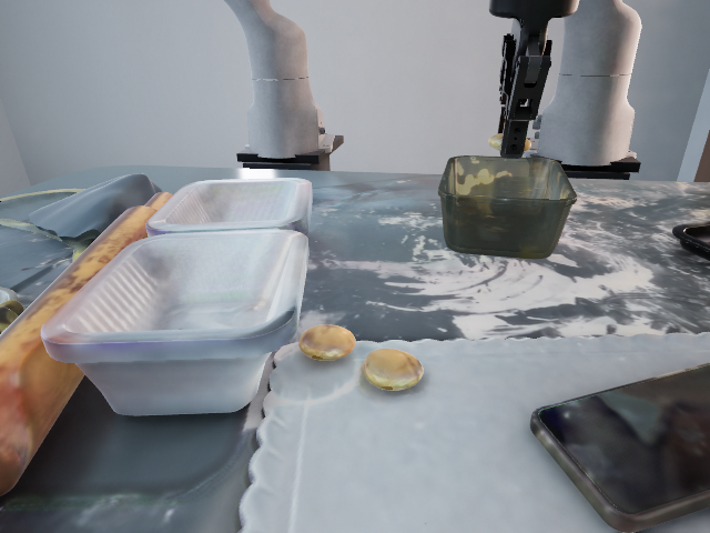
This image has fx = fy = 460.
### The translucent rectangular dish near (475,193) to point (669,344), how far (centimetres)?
32

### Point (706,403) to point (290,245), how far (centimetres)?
29

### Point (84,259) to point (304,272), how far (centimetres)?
19

